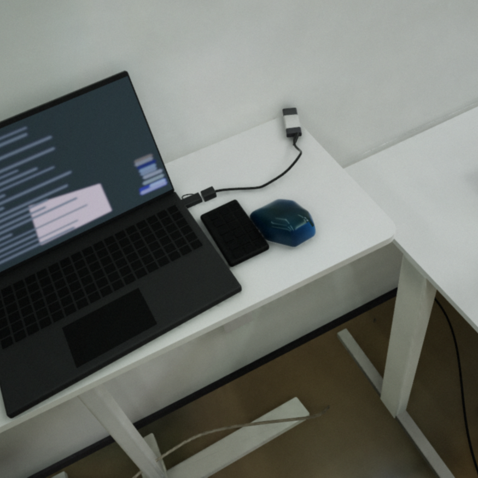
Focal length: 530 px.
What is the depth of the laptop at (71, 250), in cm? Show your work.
True span ≈ 37.3 cm
Edge pixels: (2, 120), (126, 354)
Span in the image = √((126 − 2)² + (354 − 120)²) = 265 px
Distance from the camera = focal length × true span ÷ span in the image = 530 × 37.3 ÷ 265 = 74.6 cm
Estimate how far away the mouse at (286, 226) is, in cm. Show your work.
True span ≈ 8.5 cm
Edge pixels: (271, 201), (298, 246)
Span in the image = √((298 − 271)² + (246 − 201)²) = 52 px
Distance from the camera = focal length × true span ÷ span in the image = 530 × 8.5 ÷ 52 = 86.6 cm
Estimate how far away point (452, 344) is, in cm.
165.9
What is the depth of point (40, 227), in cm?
83.4
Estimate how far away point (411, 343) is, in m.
1.202
